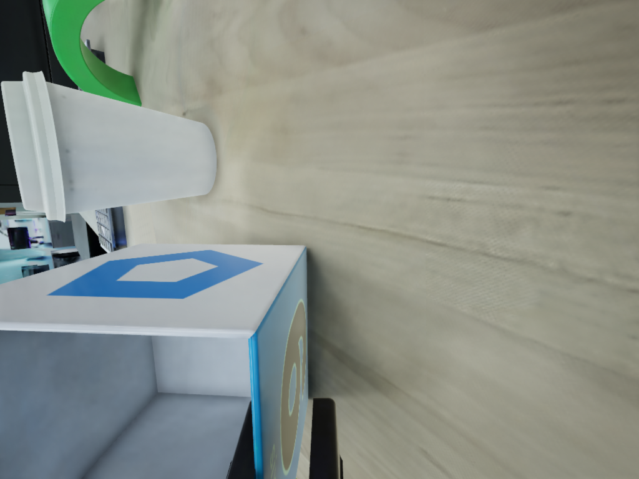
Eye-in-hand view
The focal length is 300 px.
From the end effector's own viewpoint, up or down to point at the spot at (x=210, y=37)? Answer: up
Is the spot at (x=374, y=420) beyond where the jaws end up after a 6 centimetres advance along their pointing direction? Yes or no? Answer: no
What's the depth to the spot at (x=210, y=37)? A rough figure will do. Write numbers in words. Answer: twenty centimetres
What's the spacing between the jaw tips and the spot at (x=482, y=13)? A rough figure will do. Write numbers in words. Answer: fourteen centimetres
To get my fingers lined up with the spot at (x=210, y=37), which way and how far do I move sideways? A rough figure will do. Write numbers in words. Answer: left: six centimetres
In order to align with the spot at (x=374, y=420), should the arm translate left or right? Answer: right
